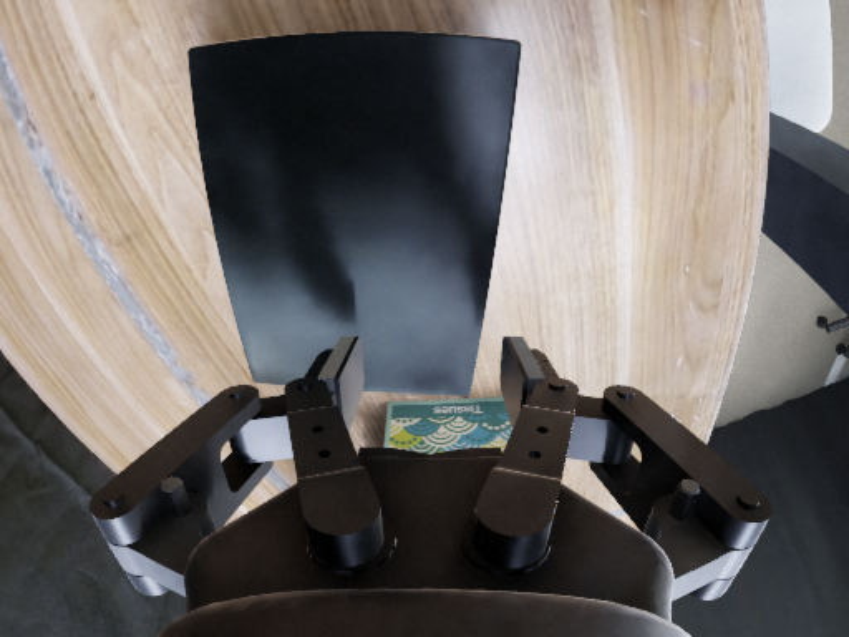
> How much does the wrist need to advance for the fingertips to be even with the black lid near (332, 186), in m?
0.011 m
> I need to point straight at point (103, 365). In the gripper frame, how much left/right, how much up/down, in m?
Left 0.308 m and down 0.082 m
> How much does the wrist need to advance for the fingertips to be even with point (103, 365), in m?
0.147 m
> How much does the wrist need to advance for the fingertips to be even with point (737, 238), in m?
0.109 m
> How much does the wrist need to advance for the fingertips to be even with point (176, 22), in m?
0.064 m
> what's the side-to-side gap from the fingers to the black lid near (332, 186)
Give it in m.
Left 0.036 m
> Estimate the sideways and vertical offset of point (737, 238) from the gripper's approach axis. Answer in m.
Right 0.212 m and up 0.041 m
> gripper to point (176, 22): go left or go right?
Left
